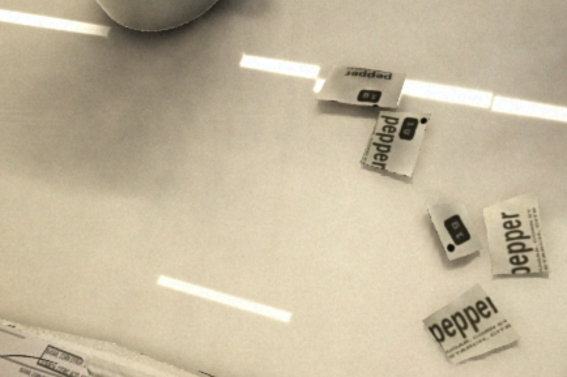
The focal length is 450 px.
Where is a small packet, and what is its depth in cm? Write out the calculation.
Pixel: (387, 153)
Edges: (372, 131), (420, 146)
Size in pixels = sqrt((420 - 372)^2 + (146 - 131)^2) = 50 px
True size: about 2.2 cm
Depth = focal length * true size / size in pixels = 450 * 2.2 / 50 = 19.8 cm
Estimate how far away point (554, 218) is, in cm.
17.2
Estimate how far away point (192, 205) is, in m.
0.198
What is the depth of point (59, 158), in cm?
21.7
